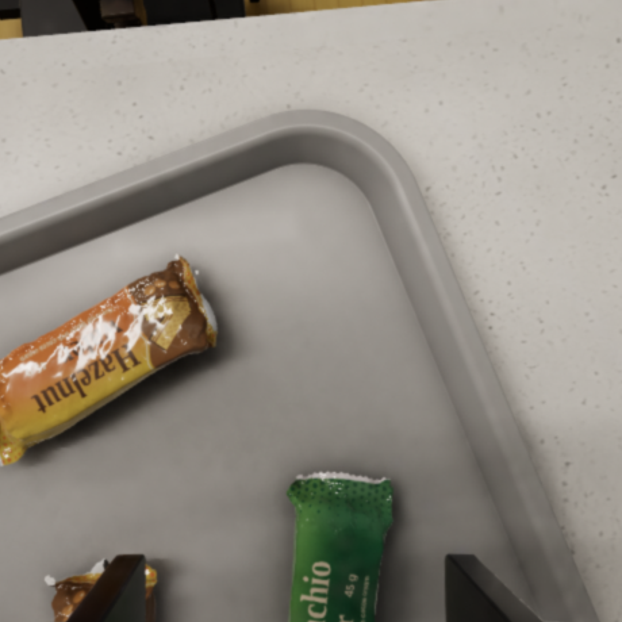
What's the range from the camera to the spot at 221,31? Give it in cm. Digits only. 25.2
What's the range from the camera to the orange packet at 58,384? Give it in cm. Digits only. 19.7
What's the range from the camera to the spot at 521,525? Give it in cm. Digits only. 23.2
